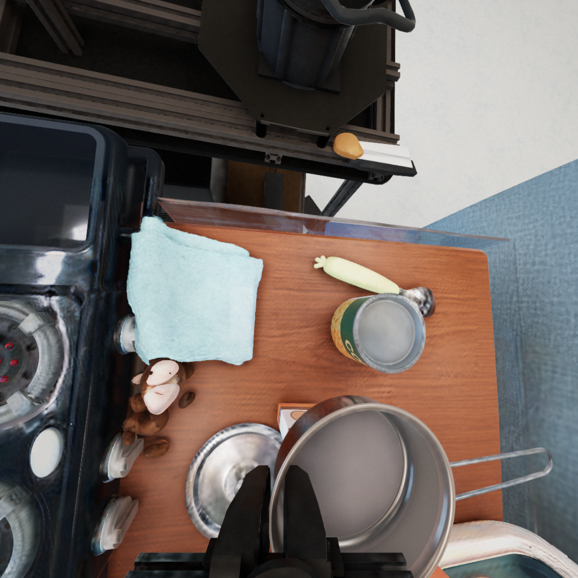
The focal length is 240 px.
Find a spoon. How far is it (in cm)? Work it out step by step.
Position in the image: (375, 280)
Edge pixels: (320, 256), (435, 306)
Size in the image = √((435 - 320)² + (306 - 256)²) = 125 px
True size ≈ 13.8 cm
Depth = focal length · true size / size in the image = 240 · 13.8 / 125 = 26.5 cm
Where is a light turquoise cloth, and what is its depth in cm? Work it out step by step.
Position in the image: (201, 313)
Edge pixels: (186, 361), (198, 235)
Size in the image = √((198 - 186)² + (361 - 235)²) = 127 px
True size ≈ 11.4 cm
Depth = focal length · true size / size in the image = 240 · 11.4 / 127 = 21.5 cm
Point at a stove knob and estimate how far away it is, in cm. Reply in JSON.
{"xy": [114, 521], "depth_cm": 17.4}
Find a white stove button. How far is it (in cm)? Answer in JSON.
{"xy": [44, 443], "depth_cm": 15.9}
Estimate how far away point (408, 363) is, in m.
0.200
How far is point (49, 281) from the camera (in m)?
0.171
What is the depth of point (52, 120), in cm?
18.3
